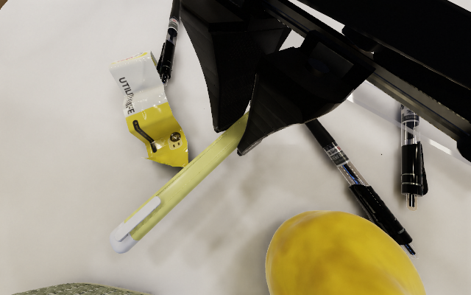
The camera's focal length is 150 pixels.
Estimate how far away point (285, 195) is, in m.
0.131
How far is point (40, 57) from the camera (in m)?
0.188
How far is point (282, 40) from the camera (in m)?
0.082
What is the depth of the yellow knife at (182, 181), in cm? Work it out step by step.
True size ≈ 1.5 cm
Edges: (176, 174), (191, 191)
Size in pixels = √((191 − 176)² + (191 − 174)²) = 23 px
Distance = focal length × true size / size in pixels = 150 × 1.5 / 23 = 9.8 cm
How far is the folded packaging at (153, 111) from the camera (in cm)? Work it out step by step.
True size ≈ 3.8 cm
Edges: (126, 122), (169, 106)
Size in pixels = √((169 − 126)² + (122 − 106)²) = 46 px
Distance = focal length × true size / size in pixels = 150 × 3.8 / 46 = 12.4 cm
